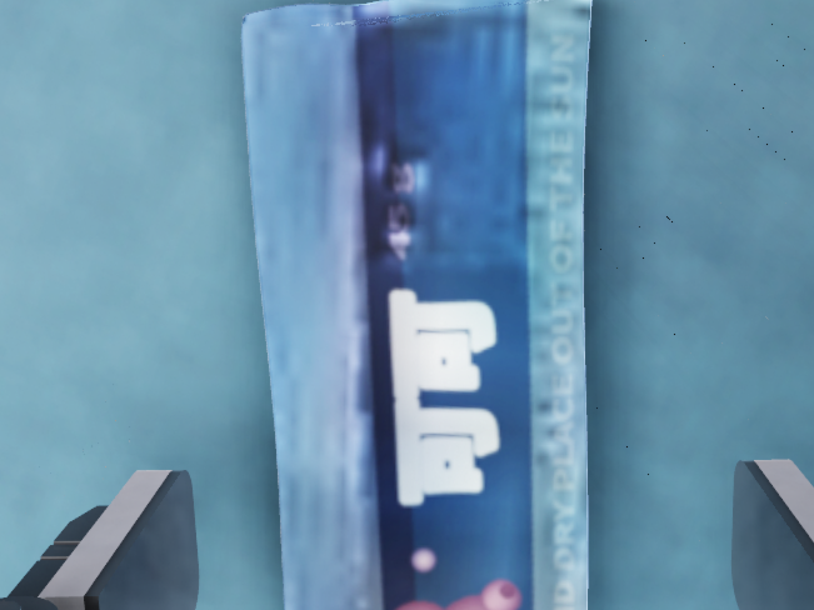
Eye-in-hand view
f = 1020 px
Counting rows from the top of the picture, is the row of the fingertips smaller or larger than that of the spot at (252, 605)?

smaller

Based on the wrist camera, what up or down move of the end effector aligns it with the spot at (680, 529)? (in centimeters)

1.8 down

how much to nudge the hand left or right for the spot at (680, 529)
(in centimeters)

4.0 to the right

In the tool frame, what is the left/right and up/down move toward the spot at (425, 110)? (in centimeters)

0.6 to the left, 5.9 up

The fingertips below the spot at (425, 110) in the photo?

yes

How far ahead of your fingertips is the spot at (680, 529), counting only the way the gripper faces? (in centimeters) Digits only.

3.3

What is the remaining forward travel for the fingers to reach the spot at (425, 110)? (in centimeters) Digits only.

1.1

